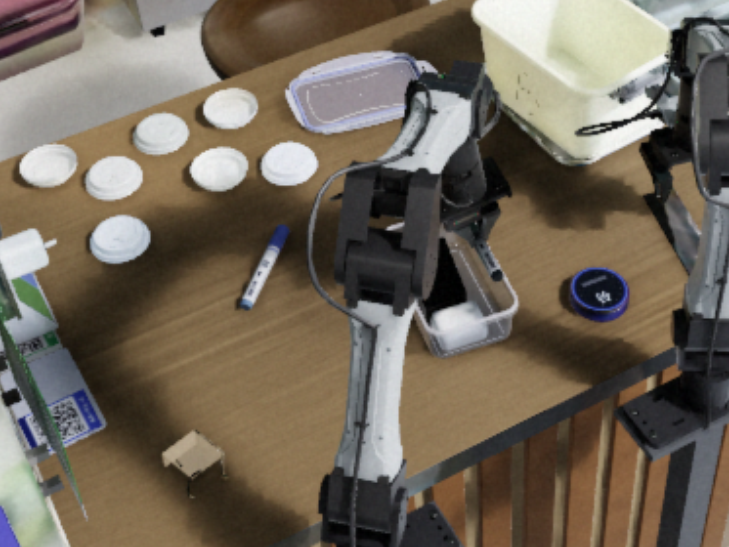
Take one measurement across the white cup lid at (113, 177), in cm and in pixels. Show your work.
Physical span: about 8.0 cm
Edge pixels: (85, 177), (142, 177)
Span in pixels = 142 - 85 = 57 px
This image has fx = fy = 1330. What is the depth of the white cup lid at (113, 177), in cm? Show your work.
Depth = focal length * physical span / span in pixels = 1330 * 8.0 / 57 = 186.7 cm
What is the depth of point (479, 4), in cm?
196.3
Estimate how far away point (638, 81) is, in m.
1.842
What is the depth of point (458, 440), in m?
1.603
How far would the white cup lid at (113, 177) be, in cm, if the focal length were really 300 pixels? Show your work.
Depth = focal length * physical span / span in pixels = 300 * 8.0 / 57 = 42.1 cm
